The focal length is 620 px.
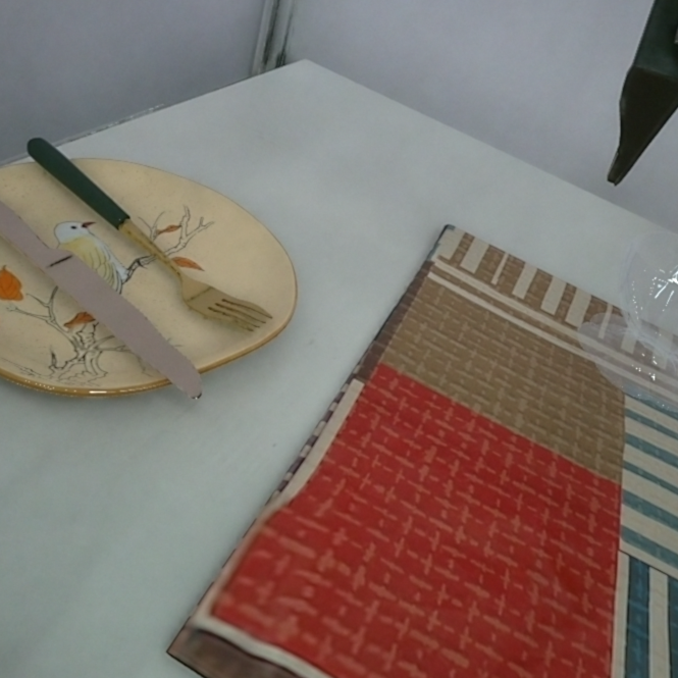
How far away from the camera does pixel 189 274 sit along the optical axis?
1.214ft

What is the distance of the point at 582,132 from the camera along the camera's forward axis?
0.702 meters

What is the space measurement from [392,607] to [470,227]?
0.364 metres

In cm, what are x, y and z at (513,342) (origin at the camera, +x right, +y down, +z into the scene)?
(12.0, 0.2, 42.8)

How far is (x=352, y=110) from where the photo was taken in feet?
2.176

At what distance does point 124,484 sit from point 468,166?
499 mm

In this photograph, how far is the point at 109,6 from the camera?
1.757 feet

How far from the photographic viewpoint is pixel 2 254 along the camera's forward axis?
335 millimetres

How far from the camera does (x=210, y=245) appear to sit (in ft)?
1.292

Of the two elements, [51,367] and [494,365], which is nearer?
[51,367]

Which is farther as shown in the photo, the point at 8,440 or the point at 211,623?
the point at 8,440

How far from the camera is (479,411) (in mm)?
365

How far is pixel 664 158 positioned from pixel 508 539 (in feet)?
1.802

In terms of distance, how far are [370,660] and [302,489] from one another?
78mm

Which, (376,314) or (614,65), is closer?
(376,314)

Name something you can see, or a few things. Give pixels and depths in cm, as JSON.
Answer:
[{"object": "utensil", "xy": [72, 179], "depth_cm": 36.3}, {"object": "knife", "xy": [133, 329], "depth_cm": 29.2}, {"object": "clear glass cup", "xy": [663, 269], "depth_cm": 45.7}]

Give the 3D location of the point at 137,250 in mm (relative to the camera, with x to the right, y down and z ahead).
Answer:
(-123, -54, 373)

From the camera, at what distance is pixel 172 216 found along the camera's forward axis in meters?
0.403
